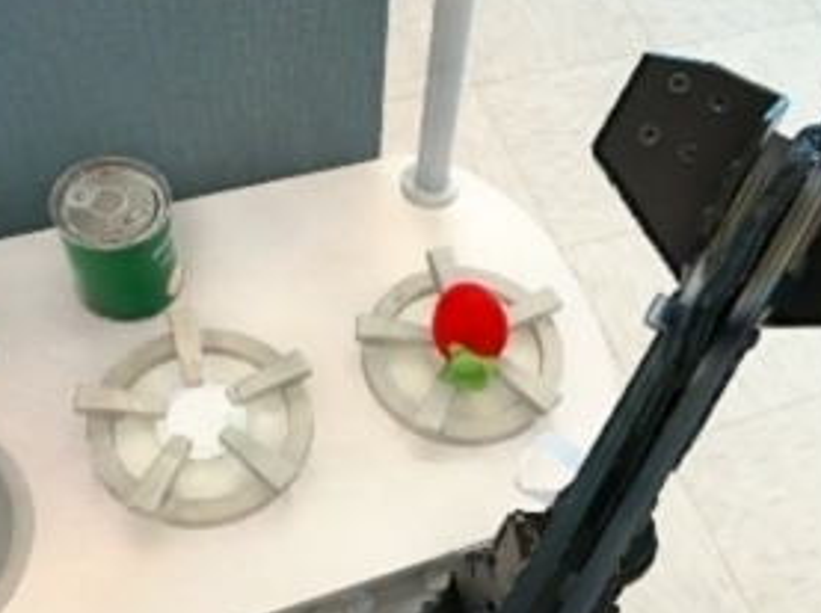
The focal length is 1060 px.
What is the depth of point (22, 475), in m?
0.612
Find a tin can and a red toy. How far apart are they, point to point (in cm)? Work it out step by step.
Tin can: pixel (123, 205), depth ~ 62.3 cm
Red toy: pixel (463, 321), depth ~ 63.9 cm
Difference in the image plane ~ 21.0 cm
Depth difference = 63.9 - 62.3 = 1.6 cm
Distance = sqrt(difference in the image plane**2 + depth difference**2) = sqrt(21.0**2 + 1.6**2) = 21.1 cm
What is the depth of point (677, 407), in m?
0.259
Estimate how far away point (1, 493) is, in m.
0.626
